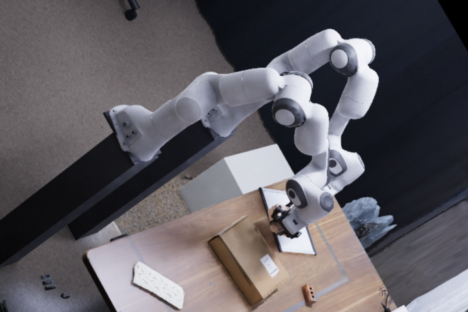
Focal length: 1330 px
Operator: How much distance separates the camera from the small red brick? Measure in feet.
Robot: ~16.3 ft.
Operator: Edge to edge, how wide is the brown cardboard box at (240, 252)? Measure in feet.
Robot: ~0.9 ft.
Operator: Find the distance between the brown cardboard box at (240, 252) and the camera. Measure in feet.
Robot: ~15.5 ft.
